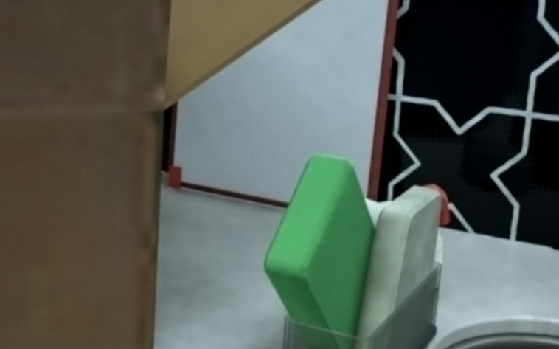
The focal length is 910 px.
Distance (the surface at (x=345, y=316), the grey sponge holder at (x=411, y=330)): 5 centimeters
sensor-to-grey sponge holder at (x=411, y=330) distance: 51 centimeters
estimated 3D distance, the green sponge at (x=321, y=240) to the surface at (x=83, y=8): 15 centimeters
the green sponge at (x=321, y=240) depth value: 43 centimeters
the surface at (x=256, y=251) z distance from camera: 69 centimeters
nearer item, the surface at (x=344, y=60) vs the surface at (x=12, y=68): The surface at (x=12, y=68)
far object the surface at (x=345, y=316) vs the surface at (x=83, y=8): The surface at (x=345, y=316)
